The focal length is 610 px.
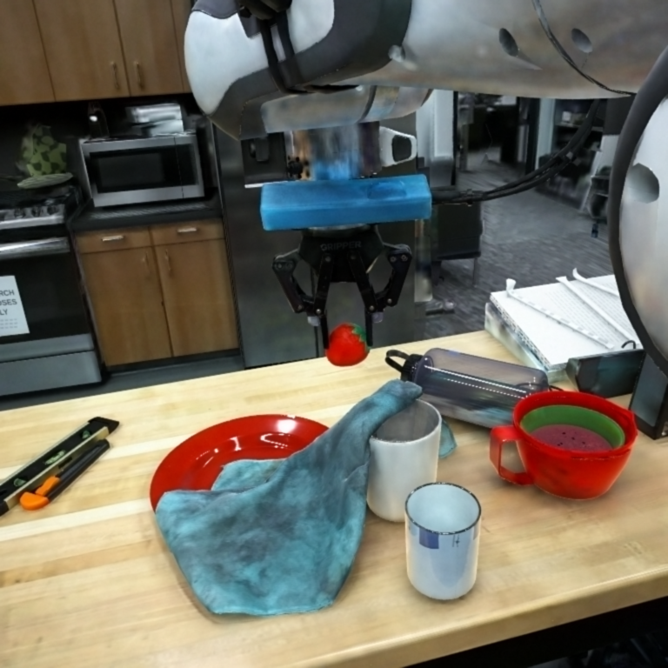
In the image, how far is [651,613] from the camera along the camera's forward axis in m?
0.67

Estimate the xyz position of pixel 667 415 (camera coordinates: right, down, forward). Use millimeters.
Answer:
(441, 107, 805)

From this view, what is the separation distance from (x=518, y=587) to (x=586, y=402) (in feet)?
0.91

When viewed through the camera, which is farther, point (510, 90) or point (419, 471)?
point (419, 471)

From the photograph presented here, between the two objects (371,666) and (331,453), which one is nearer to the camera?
(371,666)

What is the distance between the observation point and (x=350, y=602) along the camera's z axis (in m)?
0.61

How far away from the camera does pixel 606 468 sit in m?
0.68

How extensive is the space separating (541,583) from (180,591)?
0.37 meters

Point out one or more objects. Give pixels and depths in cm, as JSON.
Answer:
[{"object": "teal cloth", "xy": [273, 532], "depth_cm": 66.9}, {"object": "red bowl", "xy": [547, 466], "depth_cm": 70.5}, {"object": "red toy", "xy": [348, 344], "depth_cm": 61.8}, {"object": "green bowl", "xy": [616, 437], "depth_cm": 73.8}, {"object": "paper tray", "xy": [516, 344], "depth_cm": 104.2}, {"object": "white cup", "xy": [452, 563], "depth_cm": 57.6}]

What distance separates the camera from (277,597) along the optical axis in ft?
2.02

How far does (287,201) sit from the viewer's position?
48.4 cm

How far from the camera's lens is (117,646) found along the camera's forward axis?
0.58 metres

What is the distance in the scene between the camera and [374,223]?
1.642 feet

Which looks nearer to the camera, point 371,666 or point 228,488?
point 371,666

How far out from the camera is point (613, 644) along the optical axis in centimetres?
138.9

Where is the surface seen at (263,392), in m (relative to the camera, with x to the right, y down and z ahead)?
(-0.116, 0.096, 1.000)

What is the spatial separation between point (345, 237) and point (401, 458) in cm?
25.3

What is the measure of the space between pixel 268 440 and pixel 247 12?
0.64m
